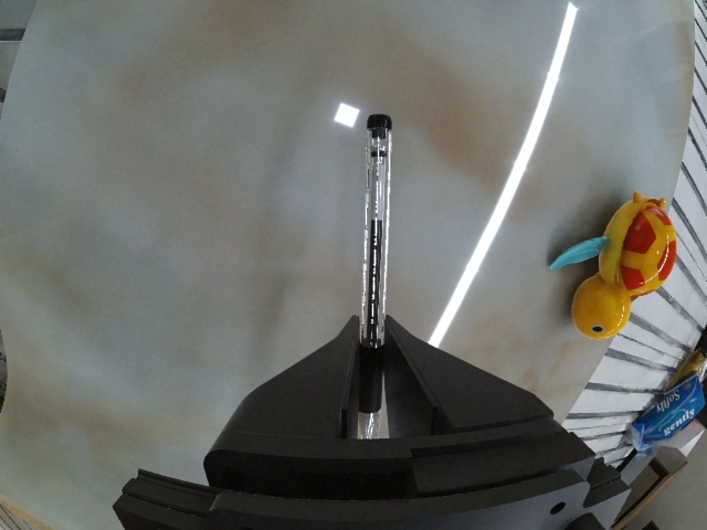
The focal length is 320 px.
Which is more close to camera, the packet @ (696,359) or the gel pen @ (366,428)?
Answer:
The gel pen
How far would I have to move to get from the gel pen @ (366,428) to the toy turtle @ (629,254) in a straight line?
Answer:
7.3 inches
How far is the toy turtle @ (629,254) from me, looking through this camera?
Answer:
5.9 inches
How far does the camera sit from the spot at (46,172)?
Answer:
4.6 inches
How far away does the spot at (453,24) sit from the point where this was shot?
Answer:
5.0 inches
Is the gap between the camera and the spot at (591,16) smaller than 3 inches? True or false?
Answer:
False
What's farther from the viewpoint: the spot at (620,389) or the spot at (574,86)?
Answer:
The spot at (620,389)
